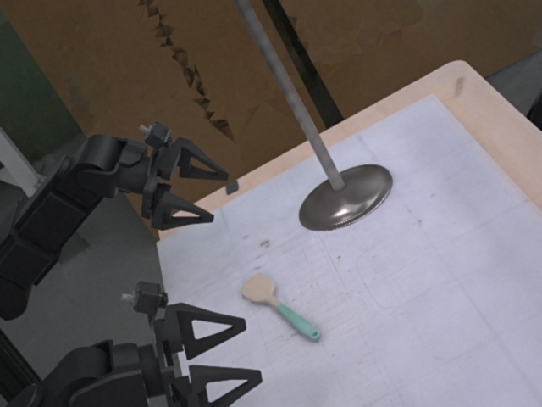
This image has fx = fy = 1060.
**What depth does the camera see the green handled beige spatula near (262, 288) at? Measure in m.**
~1.48 m

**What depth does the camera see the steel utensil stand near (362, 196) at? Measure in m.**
~1.54 m

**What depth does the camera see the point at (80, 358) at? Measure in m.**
~1.13 m

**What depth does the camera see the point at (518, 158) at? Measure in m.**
~1.49 m

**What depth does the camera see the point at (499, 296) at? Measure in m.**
~1.25 m

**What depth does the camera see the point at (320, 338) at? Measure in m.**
~1.34 m

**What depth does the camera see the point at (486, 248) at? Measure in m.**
~1.33 m

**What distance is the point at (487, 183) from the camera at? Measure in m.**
~1.44 m

